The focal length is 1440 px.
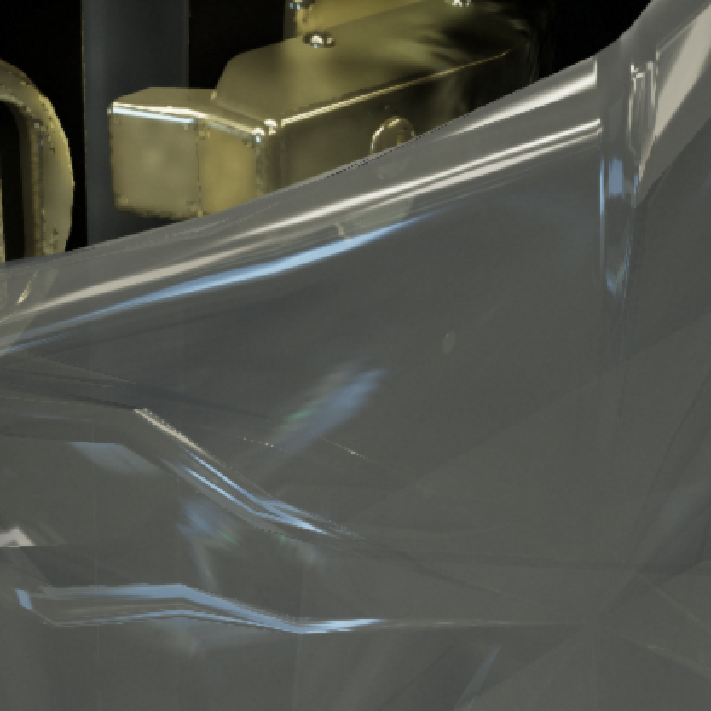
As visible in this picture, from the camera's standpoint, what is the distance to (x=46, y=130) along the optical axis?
0.493 feet

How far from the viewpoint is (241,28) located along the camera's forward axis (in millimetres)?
177

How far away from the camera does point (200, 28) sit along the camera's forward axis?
171 mm

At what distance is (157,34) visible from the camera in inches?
6.77

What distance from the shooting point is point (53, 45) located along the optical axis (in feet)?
0.495

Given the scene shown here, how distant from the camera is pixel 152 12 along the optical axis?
0.171 metres
